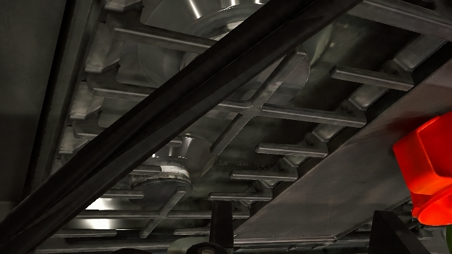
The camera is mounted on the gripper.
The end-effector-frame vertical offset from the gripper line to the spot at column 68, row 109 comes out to 0.4 inches up.
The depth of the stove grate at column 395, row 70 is 14.1 inches.
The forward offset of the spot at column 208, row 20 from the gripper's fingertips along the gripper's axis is 7.2 inches.
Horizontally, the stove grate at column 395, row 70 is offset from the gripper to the right.
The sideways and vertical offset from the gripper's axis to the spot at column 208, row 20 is 1.6 inches left and 3.1 inches up.
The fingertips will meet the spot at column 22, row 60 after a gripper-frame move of 8.5 inches left, 1.7 inches up and 9.9 inches forward.
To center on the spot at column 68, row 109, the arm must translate left.
